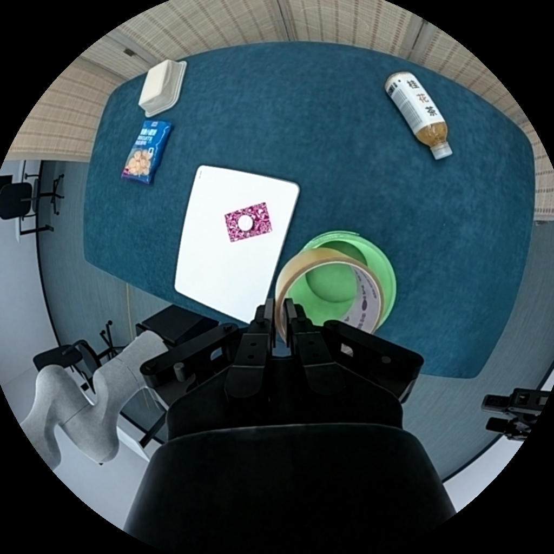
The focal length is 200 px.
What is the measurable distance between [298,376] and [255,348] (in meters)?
0.021

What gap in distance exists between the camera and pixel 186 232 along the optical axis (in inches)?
15.85

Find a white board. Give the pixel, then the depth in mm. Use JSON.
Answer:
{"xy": [232, 270], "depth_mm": 398}

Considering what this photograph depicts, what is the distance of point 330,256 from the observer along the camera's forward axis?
13.6 centimetres

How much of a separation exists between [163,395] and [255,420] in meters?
0.042

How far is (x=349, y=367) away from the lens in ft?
0.324

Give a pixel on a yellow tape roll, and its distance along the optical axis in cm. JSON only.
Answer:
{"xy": [366, 307], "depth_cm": 16.9}

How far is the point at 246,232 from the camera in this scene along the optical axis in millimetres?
370

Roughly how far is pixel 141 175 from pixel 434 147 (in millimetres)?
617

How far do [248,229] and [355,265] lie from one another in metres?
0.257

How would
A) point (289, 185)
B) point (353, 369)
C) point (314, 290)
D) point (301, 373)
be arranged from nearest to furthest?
point (301, 373)
point (353, 369)
point (289, 185)
point (314, 290)

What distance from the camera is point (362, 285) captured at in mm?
178

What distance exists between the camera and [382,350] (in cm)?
8.1

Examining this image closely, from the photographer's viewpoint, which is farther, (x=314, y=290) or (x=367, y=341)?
(x=314, y=290)

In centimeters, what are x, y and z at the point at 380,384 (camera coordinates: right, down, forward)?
(4.3, 4.5, 6.9)

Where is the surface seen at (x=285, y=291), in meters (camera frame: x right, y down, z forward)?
(0.006, 0.010, 0.141)

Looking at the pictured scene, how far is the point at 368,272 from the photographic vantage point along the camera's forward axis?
138 millimetres

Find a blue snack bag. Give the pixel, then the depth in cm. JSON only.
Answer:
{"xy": [157, 135], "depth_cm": 34.2}

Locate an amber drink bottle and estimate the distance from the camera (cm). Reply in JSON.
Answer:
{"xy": [420, 120], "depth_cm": 20.6}

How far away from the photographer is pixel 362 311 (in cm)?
17.6

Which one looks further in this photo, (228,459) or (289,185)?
(289,185)
